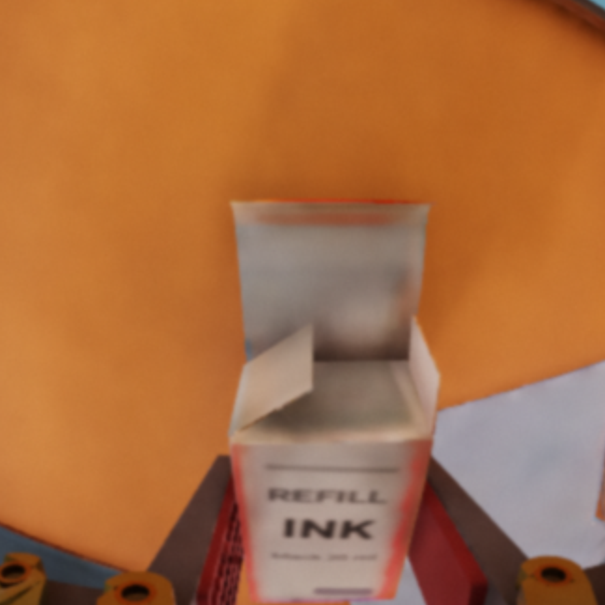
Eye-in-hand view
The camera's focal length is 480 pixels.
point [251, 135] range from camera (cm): 14
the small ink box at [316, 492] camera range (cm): 9
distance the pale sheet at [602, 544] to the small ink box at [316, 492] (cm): 25
